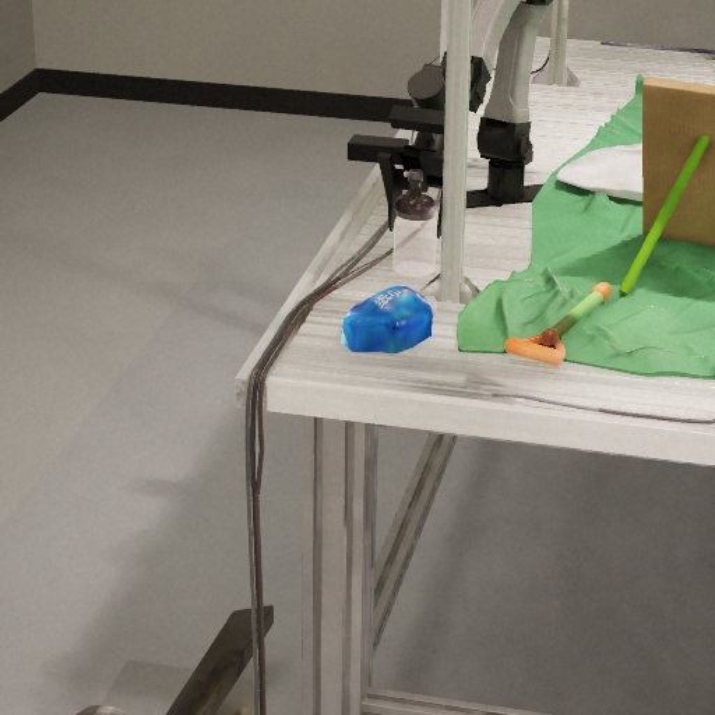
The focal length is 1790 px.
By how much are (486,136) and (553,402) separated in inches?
29.69

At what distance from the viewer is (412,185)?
8.861ft

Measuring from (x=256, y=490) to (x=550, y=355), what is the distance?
1.456 feet

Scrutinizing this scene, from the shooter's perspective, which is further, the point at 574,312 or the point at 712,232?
the point at 712,232

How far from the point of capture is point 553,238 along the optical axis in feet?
9.454

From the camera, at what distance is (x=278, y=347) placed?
2497mm

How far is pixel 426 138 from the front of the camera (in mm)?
2735

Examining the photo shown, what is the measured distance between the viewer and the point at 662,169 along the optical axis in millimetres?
2772

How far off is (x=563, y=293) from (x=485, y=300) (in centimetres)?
11.5

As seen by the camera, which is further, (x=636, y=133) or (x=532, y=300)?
(x=636, y=133)

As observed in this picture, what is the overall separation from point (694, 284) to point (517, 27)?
0.537 metres

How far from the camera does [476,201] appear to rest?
9.944 feet

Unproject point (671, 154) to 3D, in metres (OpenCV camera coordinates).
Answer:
(0.479, -0.310, 2.741)

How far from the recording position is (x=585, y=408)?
2351 millimetres

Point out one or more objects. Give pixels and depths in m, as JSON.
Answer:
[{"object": "blue plastic package", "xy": [407, 314], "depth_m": 2.522}, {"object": "white cloth", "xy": [617, 175], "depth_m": 3.081}, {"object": "transparent bottle", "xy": [409, 256], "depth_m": 2.729}]

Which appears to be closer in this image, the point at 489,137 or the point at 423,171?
the point at 423,171

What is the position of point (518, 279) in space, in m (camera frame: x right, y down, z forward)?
(0.242, -0.116, 2.691)

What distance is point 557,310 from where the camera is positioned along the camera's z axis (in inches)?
102.15
